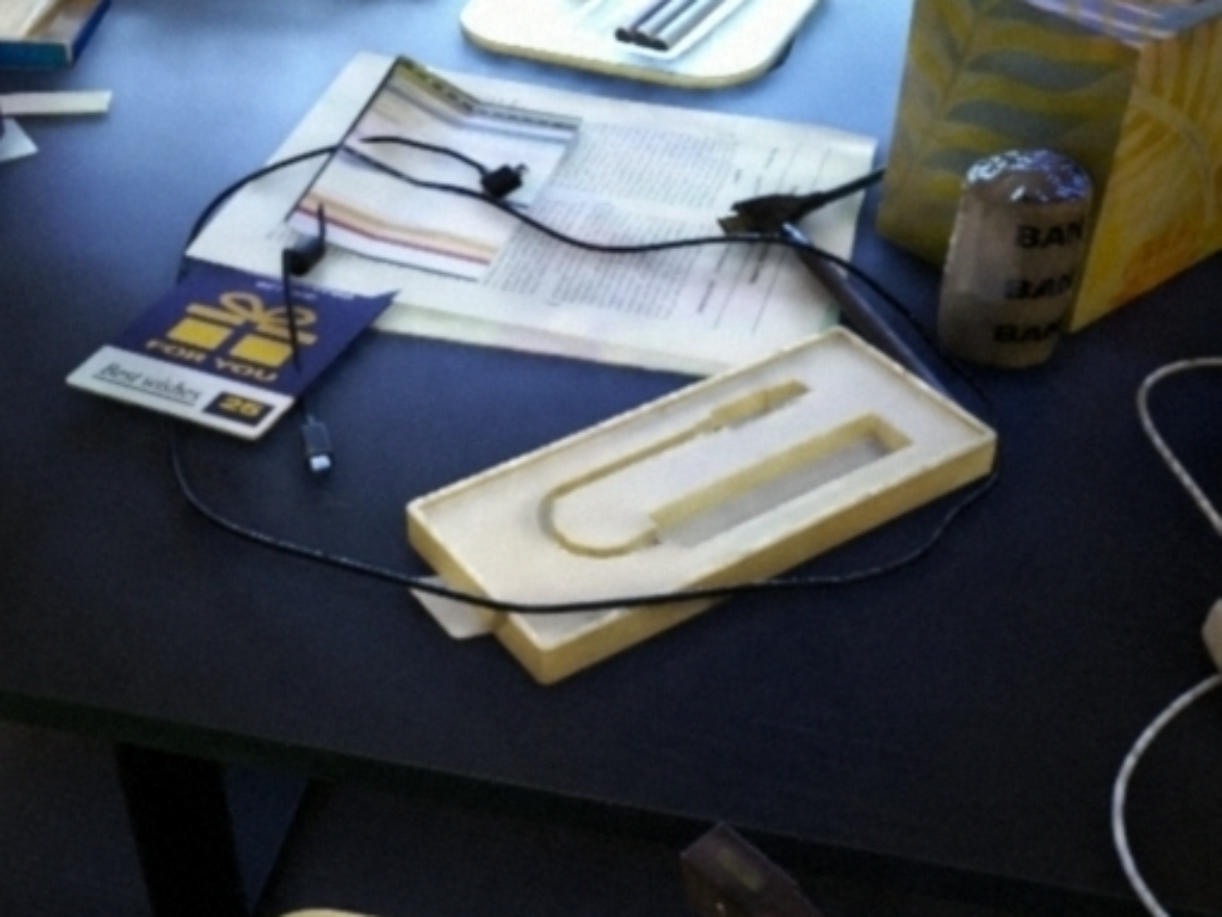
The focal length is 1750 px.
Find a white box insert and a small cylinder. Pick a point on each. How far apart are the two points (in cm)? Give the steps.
White box insert: pixel (643, 509), depth ≈ 63.7 cm
Small cylinder: pixel (1006, 254), depth ≈ 68.2 cm
Offset in the image plane ≈ 17.8 cm
Depth offset = 68.2 - 63.7 = 4.5 cm
Straight-line distance = √(offset in the image plane² + depth offset²) = √(17.8² + 4.5²) = 18.4 cm
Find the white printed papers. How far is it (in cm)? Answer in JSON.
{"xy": [710, 309], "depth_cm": 75.5}
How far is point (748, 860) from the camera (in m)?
0.453
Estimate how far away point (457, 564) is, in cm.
61.6
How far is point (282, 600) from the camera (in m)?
0.629
